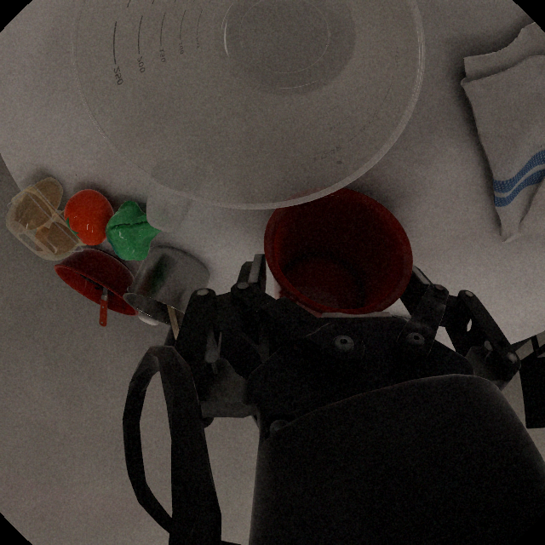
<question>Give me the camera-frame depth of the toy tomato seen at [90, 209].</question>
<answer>18.2 centimetres.</answer>
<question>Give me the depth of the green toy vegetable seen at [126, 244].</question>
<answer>19.5 centimetres.</answer>
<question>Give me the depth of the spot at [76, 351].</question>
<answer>47.5 centimetres.</answer>
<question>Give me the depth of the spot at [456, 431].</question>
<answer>2.7 centimetres.</answer>
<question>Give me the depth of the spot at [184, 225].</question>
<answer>23.1 centimetres.</answer>
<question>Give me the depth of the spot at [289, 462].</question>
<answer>3.8 centimetres.</answer>
